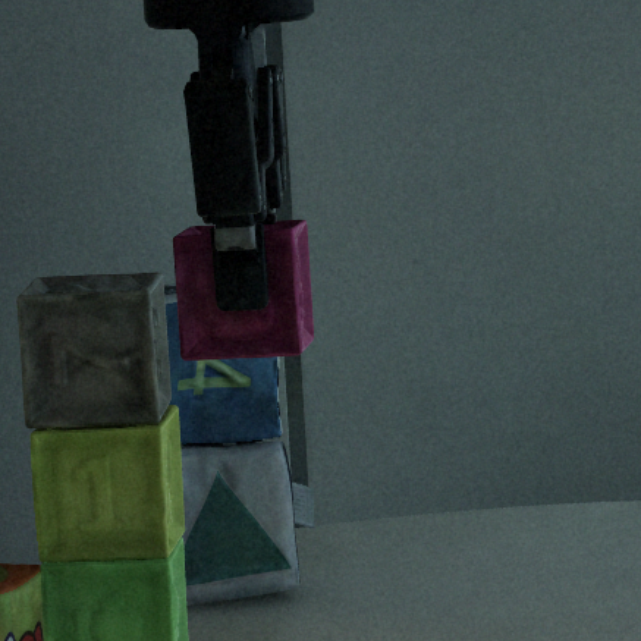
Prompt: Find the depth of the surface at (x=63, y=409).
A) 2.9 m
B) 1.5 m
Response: B

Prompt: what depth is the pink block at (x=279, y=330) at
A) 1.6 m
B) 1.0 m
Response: A

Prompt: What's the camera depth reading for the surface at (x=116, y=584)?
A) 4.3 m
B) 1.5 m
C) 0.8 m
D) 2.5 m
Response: B

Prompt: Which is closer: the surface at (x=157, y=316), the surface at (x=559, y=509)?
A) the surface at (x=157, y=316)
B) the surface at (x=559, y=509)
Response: A

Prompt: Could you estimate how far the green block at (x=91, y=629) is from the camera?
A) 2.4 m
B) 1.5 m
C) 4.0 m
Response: B

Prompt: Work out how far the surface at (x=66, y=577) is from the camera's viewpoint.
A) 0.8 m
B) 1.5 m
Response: B

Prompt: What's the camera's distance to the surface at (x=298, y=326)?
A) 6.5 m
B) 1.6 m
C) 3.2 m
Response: B

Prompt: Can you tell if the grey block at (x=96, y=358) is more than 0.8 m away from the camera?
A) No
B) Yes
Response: B

